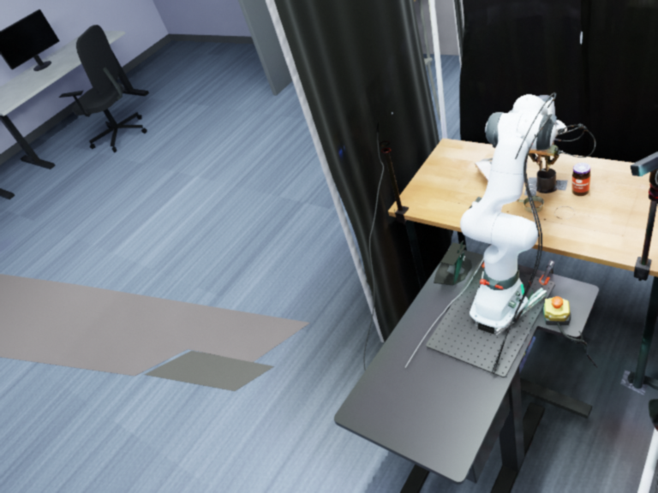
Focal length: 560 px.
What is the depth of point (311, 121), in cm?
217.3
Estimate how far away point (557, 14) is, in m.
2.38
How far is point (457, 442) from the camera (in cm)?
177.6
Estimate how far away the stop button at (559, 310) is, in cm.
187.4
